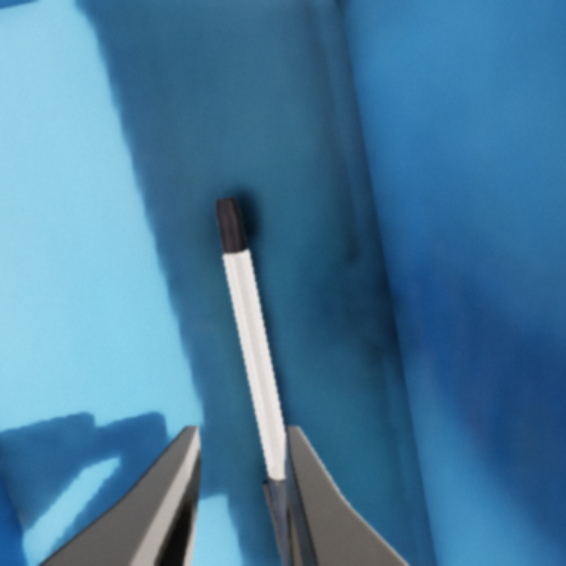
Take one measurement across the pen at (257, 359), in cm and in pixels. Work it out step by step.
True size ≈ 9.2 cm
Edges: (224, 197), (281, 478)
Size in pixels = sqrt((281 - 224)^2 + (478 - 197)^2) = 287 px
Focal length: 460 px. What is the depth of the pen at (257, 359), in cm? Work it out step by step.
Depth = focal length * true size / size in pixels = 460 * 9.2 / 287 = 14.7 cm
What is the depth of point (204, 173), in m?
0.14
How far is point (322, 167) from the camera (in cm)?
14.1
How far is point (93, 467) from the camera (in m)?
0.15
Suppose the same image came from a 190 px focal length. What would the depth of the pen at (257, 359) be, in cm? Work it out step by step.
Depth = focal length * true size / size in pixels = 190 * 9.2 / 287 = 6.1 cm
